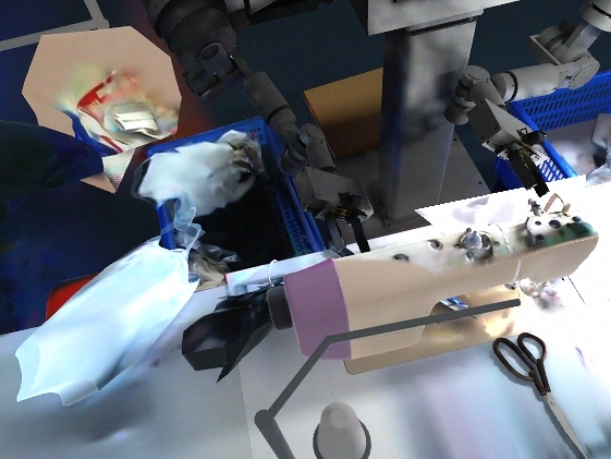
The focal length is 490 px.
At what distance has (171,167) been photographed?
1.47 metres

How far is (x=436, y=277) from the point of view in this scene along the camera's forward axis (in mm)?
807

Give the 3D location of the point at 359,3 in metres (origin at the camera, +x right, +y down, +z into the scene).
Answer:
(0.106, -0.442, 0.986)

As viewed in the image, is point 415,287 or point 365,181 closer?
point 415,287

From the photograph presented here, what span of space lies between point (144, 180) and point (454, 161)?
3.266 ft

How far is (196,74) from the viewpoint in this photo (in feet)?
3.93

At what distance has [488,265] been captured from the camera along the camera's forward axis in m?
0.81

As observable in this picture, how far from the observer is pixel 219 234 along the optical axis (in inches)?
58.01

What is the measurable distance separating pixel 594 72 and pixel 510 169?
497 mm

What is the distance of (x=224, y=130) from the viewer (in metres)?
1.59

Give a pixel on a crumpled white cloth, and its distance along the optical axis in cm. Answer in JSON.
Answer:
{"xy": [167, 173], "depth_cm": 145.7}

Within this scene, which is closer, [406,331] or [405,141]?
[406,331]

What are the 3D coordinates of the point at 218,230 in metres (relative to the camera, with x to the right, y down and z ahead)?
(-0.264, 0.003, 1.479)

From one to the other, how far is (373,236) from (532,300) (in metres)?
0.58

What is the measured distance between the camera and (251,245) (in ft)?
4.72

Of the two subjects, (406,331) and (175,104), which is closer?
(406,331)

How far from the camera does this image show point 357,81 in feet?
6.25

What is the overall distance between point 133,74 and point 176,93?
0.23 metres

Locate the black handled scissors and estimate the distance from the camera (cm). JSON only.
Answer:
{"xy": [552, 403], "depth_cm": 86.8}
